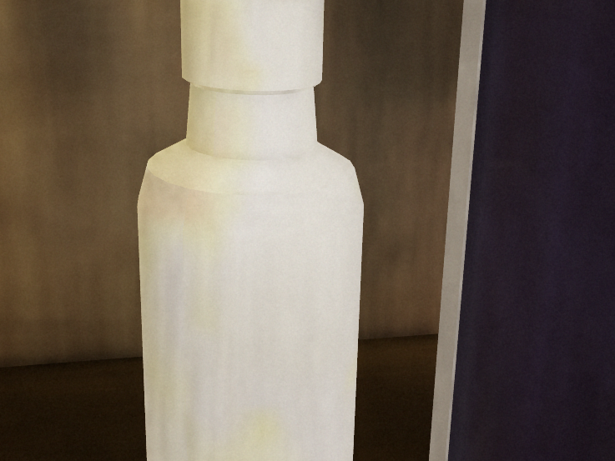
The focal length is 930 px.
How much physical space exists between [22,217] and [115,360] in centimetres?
7.0

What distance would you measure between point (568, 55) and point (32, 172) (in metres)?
0.22

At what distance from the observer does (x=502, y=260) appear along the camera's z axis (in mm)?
230

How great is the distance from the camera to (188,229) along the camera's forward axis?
15.4 centimetres

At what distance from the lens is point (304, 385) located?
0.539 feet

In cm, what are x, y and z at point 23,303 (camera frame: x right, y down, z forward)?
(-11.1, 2.9, 36.5)

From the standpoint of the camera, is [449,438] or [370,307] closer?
[449,438]

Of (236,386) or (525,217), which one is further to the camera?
(525,217)

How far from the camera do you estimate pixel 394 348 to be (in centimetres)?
39.6

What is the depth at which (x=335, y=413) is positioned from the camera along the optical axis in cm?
17.2

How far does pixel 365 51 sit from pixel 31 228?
0.15m

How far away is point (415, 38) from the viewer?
0.37m

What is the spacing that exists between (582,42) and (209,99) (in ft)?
0.27

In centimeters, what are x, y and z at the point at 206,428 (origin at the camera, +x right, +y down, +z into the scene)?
(-1.8, 3.5, 16.5)

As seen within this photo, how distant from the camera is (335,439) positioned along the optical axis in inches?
6.85

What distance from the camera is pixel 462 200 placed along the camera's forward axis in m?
0.24

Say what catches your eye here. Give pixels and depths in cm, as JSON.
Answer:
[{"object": "white bottle", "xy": [236, 366], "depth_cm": 16.0}]

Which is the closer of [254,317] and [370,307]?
[254,317]
